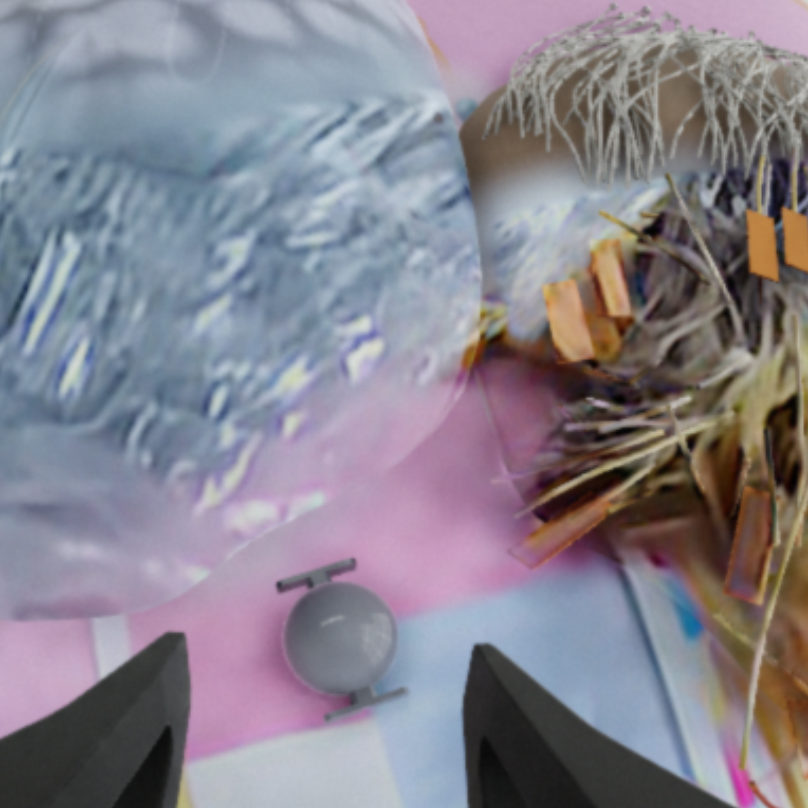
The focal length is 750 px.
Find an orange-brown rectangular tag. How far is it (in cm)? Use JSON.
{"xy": [758, 229], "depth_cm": 17.7}
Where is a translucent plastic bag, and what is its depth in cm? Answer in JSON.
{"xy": [204, 127], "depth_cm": 14.0}
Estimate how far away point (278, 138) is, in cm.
14.9
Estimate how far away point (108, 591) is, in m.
0.13
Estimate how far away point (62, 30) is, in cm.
15.1
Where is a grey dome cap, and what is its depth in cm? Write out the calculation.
Location: (354, 620)
Edges: (285, 659), (395, 620)
Apparent span = sqrt((395 - 285)^2 + (659 - 620)^2) = 117 px
Physical span ≈ 2.4 cm
Distance = focal length * physical span / apparent span = 750 * 2.4 / 117 = 15.4 cm
